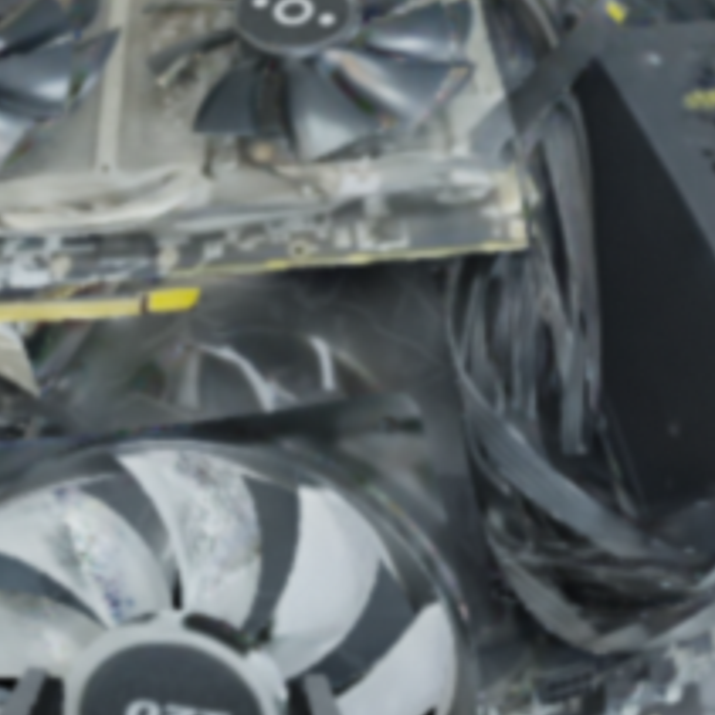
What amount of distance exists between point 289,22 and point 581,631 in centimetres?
19.7

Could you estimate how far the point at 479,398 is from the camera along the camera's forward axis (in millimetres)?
211

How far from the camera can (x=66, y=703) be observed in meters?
0.117

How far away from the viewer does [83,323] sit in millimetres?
225

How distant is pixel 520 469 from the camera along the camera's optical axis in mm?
208

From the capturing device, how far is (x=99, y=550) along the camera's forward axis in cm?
13.8

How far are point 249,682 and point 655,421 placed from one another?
0.155 meters

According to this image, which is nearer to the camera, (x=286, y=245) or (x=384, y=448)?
(x=384, y=448)

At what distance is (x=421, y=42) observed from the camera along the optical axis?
0.179 meters

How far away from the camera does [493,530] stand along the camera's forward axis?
0.699ft

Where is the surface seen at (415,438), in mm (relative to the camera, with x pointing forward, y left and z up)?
(153, -13, -18)

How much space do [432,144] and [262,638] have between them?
12.3 cm

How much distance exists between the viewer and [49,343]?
0.205m

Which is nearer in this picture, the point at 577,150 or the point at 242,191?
the point at 242,191

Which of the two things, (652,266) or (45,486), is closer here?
(45,486)

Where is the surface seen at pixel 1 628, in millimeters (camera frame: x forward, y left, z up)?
(127, 70, -60)

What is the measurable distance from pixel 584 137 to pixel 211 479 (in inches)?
6.58
